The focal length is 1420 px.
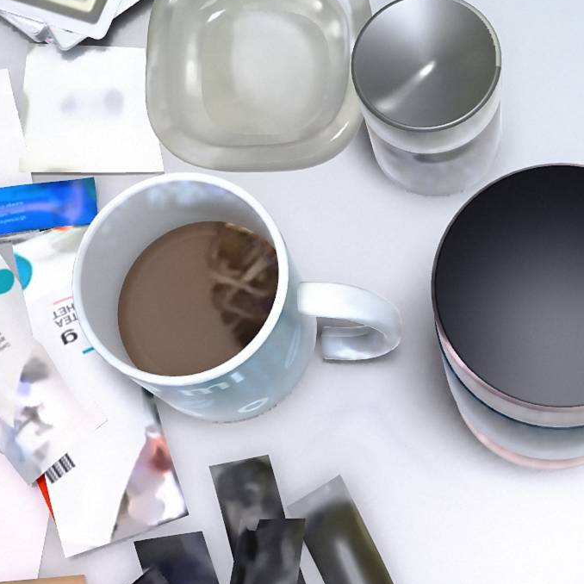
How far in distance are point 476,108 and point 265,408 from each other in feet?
0.500

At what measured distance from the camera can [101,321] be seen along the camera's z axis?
541 mm

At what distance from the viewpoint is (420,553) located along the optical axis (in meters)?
0.570

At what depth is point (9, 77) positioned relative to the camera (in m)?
0.649

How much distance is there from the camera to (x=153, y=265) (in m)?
0.570

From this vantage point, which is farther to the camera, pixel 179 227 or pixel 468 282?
pixel 179 227

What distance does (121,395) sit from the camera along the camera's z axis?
1.946 ft

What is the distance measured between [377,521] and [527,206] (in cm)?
18.0

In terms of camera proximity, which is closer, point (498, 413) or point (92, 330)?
point (498, 413)

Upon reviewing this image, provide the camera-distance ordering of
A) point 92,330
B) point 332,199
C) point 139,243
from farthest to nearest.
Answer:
point 332,199 > point 139,243 > point 92,330

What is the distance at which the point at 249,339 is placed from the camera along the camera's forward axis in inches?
21.88

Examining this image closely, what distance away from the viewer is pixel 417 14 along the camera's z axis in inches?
21.39

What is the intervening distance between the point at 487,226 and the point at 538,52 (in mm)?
193

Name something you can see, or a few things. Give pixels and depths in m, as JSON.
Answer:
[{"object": "black stick sachet", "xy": [352, 556], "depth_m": 0.563}]

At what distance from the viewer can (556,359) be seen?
1.424 ft

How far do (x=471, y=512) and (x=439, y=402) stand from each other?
47 millimetres

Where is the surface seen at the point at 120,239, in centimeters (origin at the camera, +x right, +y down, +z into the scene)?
(-6.7, -2.0, 55.0)

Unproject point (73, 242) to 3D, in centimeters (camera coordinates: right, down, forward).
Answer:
(-9.5, -2.2, 61.8)
